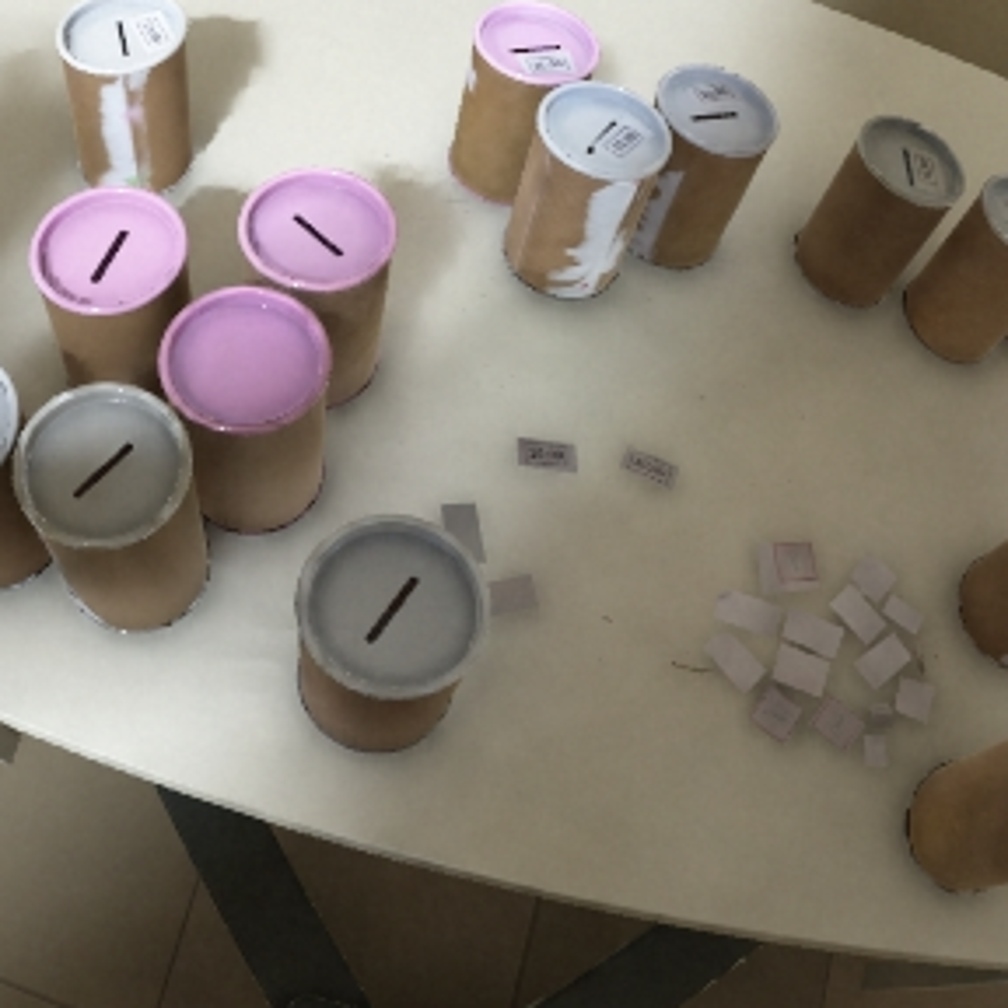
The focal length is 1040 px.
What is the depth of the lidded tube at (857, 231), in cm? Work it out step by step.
Physical span ≈ 6.7 cm
Edge pixels: (816, 203), (906, 266)
Span in the image = √((906 − 816)² + (266 − 203)²) = 110 px
Distance from the camera = focal length × physical span ÷ span in the image = 1040 × 6.7 ÷ 110 = 63.3 cm
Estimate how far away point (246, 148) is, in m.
0.621
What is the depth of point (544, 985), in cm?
104.3
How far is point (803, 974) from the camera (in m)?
1.089
